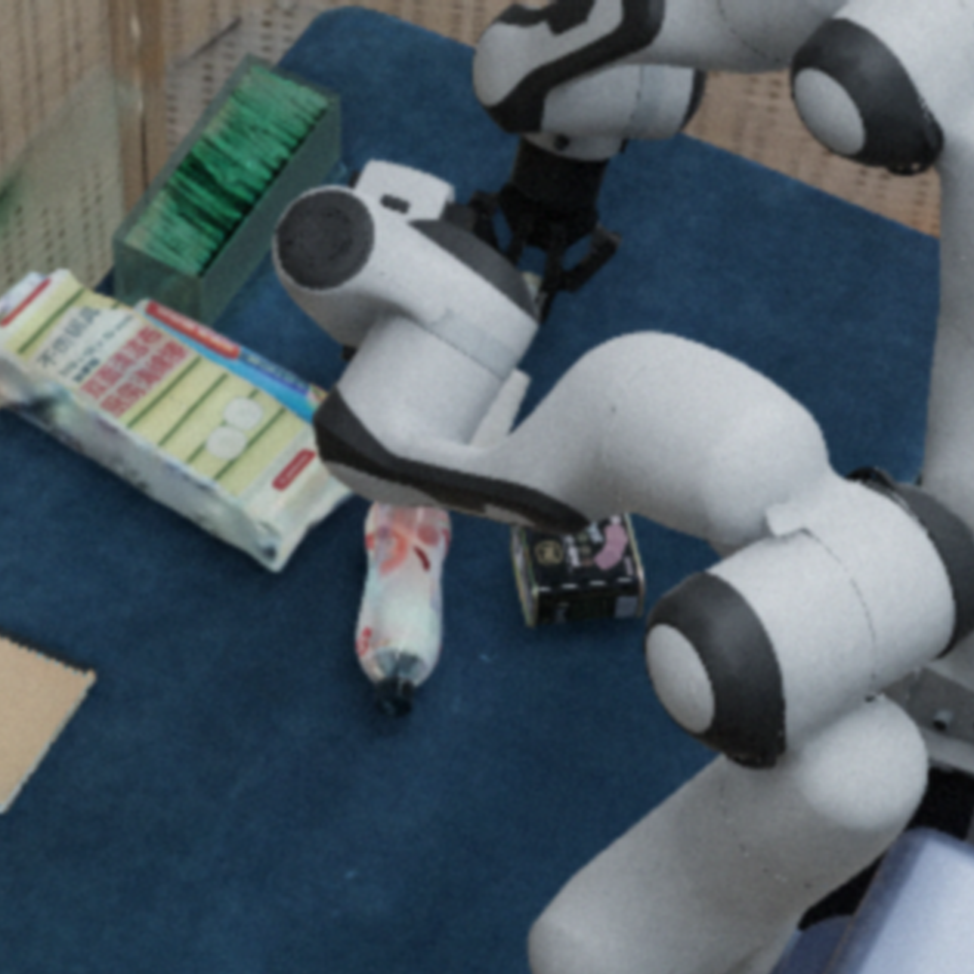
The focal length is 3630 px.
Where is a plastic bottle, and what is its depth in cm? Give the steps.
Location: (397, 632)
Edge pixels: (365, 592), (442, 599)
Span in the image = √((442 − 365)² + (599 − 592)²) = 77 px
True span ≈ 6.2 cm
Distance from the camera = focal length × true span ÷ span in the image = 3630 × 6.2 ÷ 77 = 292.3 cm
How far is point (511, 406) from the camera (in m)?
3.035
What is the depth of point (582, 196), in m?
2.962
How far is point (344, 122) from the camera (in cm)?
331.9
